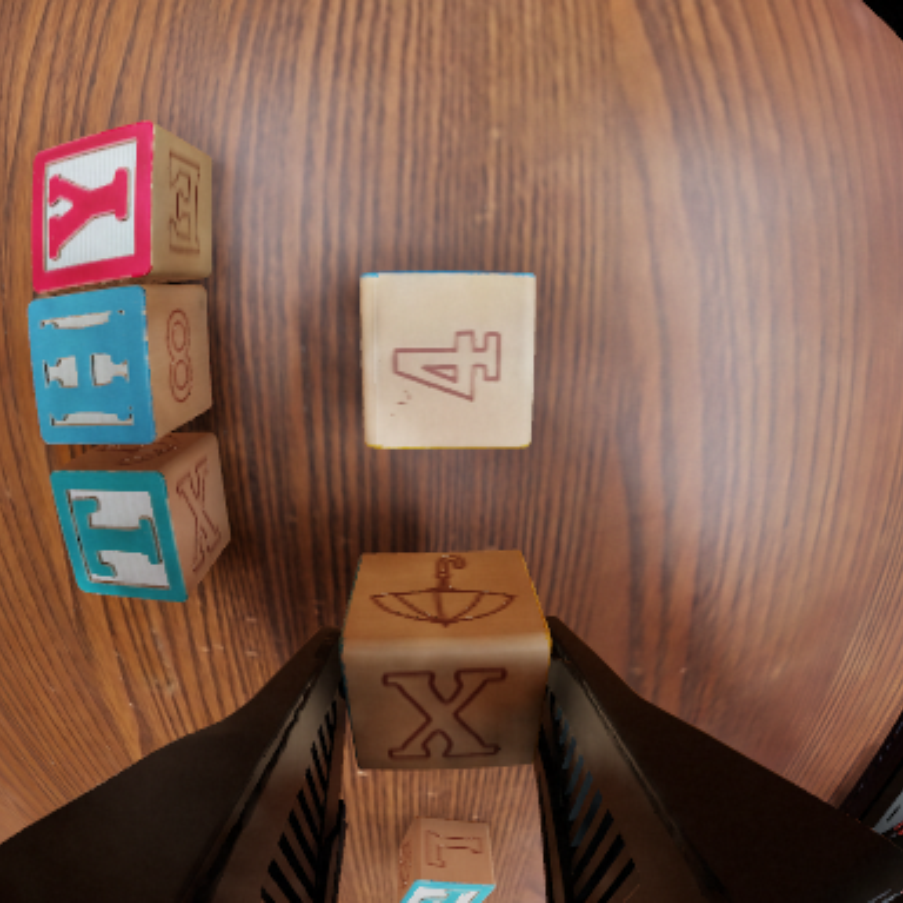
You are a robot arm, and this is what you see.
gripper-frame up/down to the block at 478,360 = Up by 2.1 inches.
distance from fingertips to the alphabet block at 175,485 = 2.4 inches.
fingertips to the block at 478,360 along approach axis = 0.4 inches.
